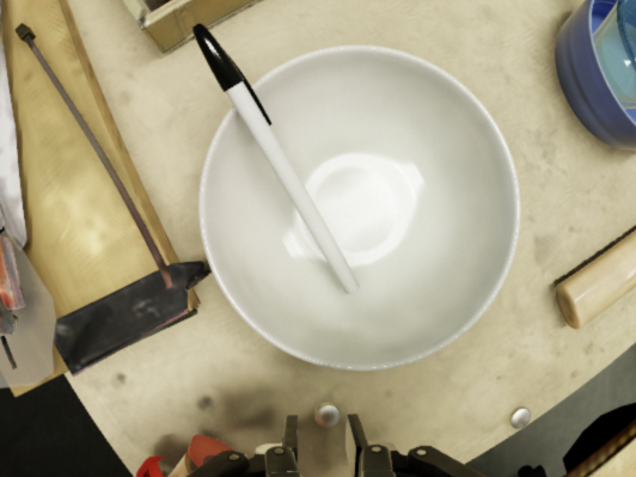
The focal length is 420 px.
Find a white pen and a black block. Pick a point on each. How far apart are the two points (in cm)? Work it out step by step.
White pen: pixel (271, 145), depth: about 17.0 cm
Black block: pixel (87, 323), depth: about 20.5 cm
Offset in the image plane: about 13.0 cm
Depth offset = 20.5 - 17.0 = 3.5 cm
Total distance = sqrt(offset in the image plane^2 + depth offset^2) = sqrt(13.0^2 + 3.5^2) = 13.5 cm
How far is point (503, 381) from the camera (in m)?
0.232
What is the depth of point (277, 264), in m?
0.212
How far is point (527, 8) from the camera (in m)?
0.205
